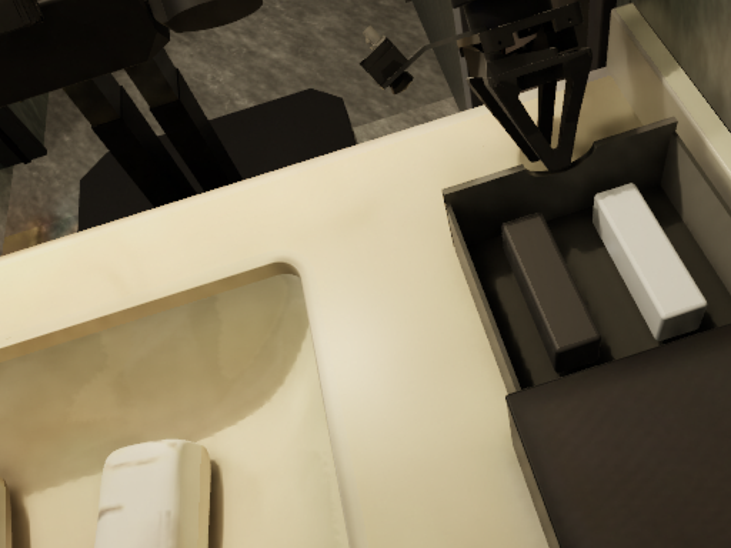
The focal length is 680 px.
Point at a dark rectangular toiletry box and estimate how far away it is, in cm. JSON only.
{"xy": [556, 304], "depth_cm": 43.1}
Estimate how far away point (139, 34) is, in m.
0.817
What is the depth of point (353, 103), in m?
1.855
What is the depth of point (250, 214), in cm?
57.4
